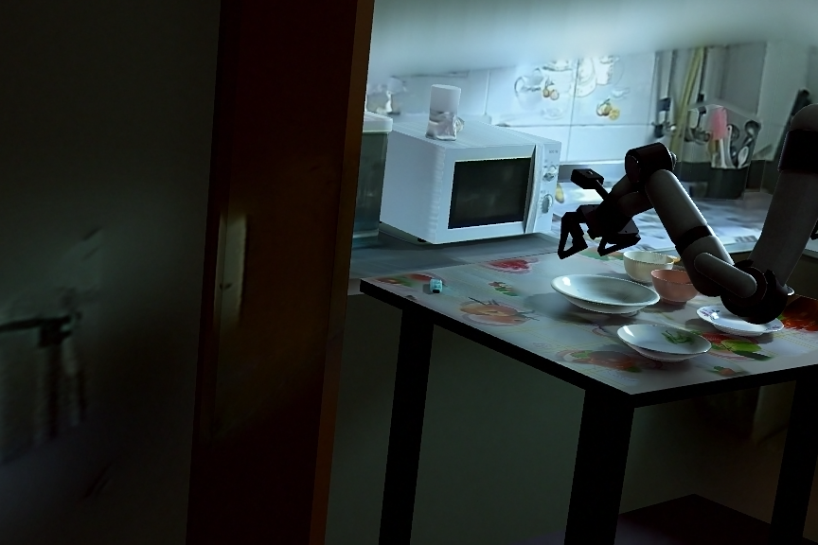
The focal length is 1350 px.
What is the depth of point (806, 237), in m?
2.01
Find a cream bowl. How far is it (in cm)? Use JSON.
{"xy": [644, 263], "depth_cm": 279.2}
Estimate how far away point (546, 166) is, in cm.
315.2
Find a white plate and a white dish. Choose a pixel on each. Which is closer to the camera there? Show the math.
White plate: at (675, 347), depth ~ 236.1 cm
White dish: at (605, 288), depth ~ 267.0 cm
Depths: 236.1 < 267.0
Closer: white plate
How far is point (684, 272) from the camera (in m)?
2.73
